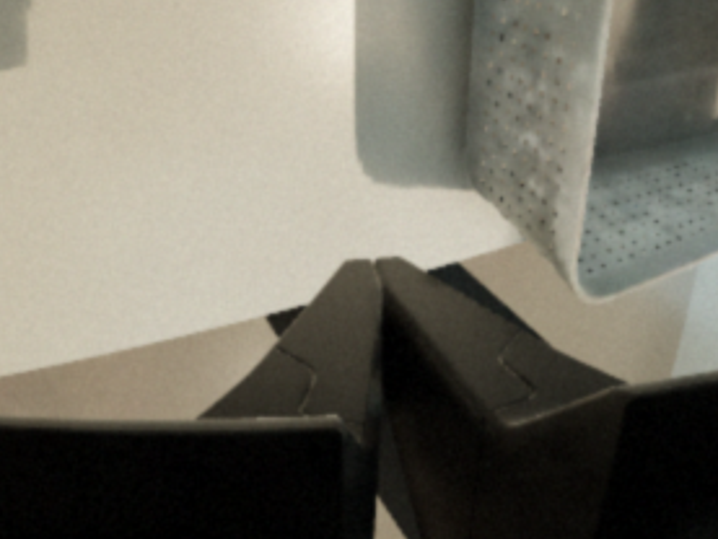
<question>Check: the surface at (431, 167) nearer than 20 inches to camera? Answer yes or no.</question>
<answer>Yes.</answer>
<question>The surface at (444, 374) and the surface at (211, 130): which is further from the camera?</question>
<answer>The surface at (211, 130).</answer>
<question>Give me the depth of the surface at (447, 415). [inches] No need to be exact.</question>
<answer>3 inches.</answer>
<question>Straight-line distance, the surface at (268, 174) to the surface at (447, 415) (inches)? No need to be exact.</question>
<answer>5 inches.</answer>
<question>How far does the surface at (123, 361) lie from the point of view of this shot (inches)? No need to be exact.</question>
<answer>44 inches.</answer>
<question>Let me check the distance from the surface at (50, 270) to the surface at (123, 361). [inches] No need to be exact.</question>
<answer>39 inches.</answer>
